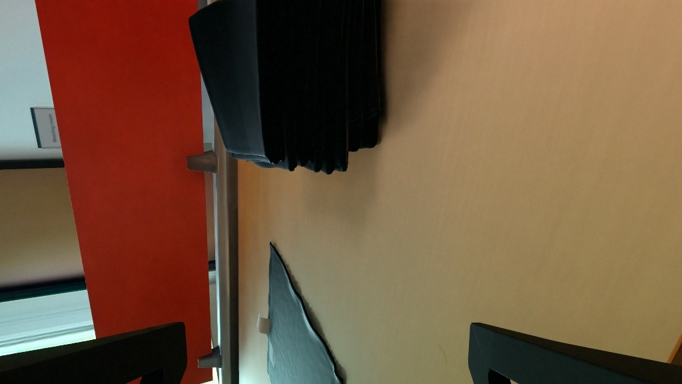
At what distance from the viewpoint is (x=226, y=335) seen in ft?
3.905

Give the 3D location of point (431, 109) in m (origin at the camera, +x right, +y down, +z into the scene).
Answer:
(0.062, -0.056, 0.253)

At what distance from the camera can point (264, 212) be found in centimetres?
73.7

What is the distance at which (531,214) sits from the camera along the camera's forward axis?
188 millimetres

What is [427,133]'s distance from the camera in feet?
0.851

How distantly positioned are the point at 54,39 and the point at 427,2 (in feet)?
2.836

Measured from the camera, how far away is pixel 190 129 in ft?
3.129

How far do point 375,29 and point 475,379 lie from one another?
0.868 ft

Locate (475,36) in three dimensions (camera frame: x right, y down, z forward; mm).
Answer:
(77, -89, 214)

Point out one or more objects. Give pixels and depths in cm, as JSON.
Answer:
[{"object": "folded black towel", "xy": [230, 83], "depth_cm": 36.1}]

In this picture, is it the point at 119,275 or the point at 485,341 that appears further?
the point at 119,275

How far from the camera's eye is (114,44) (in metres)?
0.824

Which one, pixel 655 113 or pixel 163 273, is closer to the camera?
pixel 655 113

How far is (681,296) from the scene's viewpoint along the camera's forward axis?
5.31 inches

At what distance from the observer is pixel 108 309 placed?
3.399 ft

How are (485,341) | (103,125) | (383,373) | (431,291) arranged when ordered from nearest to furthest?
(485,341), (431,291), (383,373), (103,125)

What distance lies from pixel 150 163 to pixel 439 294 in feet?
2.918

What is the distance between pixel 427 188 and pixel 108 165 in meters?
0.898
